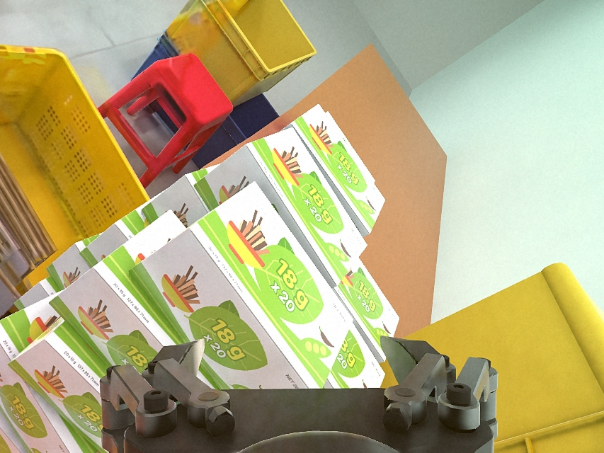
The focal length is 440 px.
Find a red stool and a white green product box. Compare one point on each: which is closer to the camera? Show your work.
Red stool: at (170, 80), depth ≈ 142.4 cm
White green product box: at (289, 317), depth ≈ 30.3 cm
Comparison: 30.3 < 142.4
Closer: white green product box
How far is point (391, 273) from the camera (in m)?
1.485
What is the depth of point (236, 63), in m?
1.634
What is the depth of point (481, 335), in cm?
63.2
